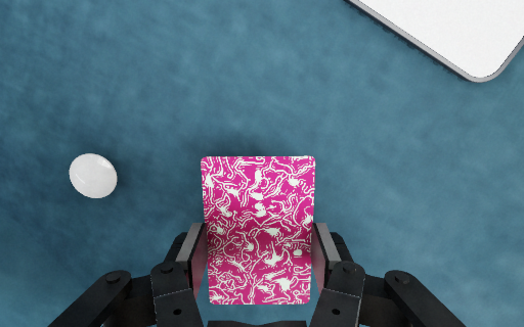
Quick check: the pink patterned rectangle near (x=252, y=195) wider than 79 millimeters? No
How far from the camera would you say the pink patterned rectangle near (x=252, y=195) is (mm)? The camera is 160 millimeters from the pink patterned rectangle near (x=252, y=195).
